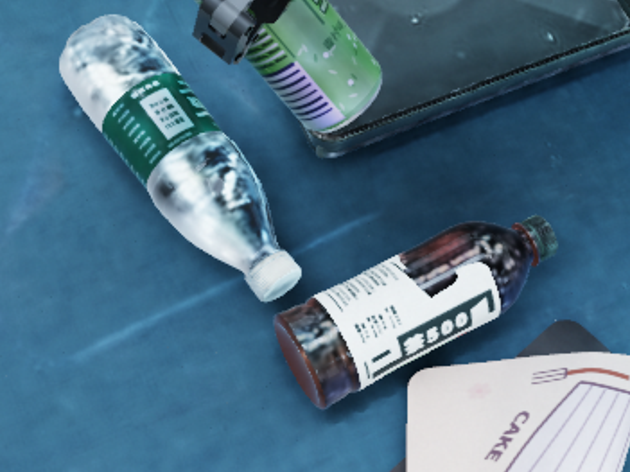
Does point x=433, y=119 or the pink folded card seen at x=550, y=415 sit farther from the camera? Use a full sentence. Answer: Checking point x=433, y=119 against the pink folded card seen at x=550, y=415, the farther from the camera turns out to be point x=433, y=119.
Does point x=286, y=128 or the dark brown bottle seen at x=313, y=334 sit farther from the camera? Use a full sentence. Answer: Checking point x=286, y=128 against the dark brown bottle seen at x=313, y=334, the farther from the camera turns out to be point x=286, y=128.
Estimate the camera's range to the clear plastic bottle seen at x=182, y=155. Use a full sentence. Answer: In this image, the depth of the clear plastic bottle seen at x=182, y=155 is roughly 80.5 centimetres.
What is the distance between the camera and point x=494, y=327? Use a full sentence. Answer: Point x=494, y=327 is at a depth of 83.6 centimetres.
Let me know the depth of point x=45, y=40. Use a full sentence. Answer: The range from the camera to point x=45, y=40 is 91.3 centimetres.
